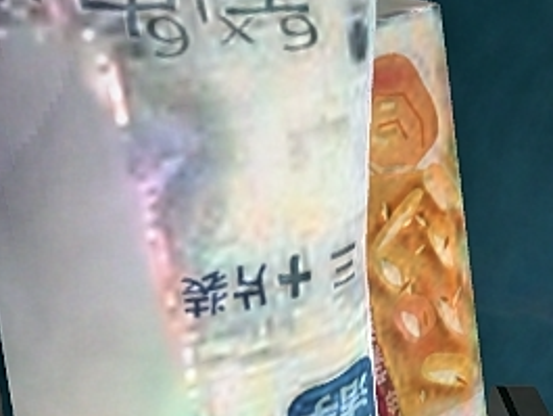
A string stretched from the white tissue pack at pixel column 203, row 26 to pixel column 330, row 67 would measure 3 cm.
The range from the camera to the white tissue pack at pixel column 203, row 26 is 18 cm.
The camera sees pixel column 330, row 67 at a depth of 20 cm.
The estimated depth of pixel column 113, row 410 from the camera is 20 cm.
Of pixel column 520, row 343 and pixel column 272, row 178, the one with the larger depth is pixel column 520, row 343.
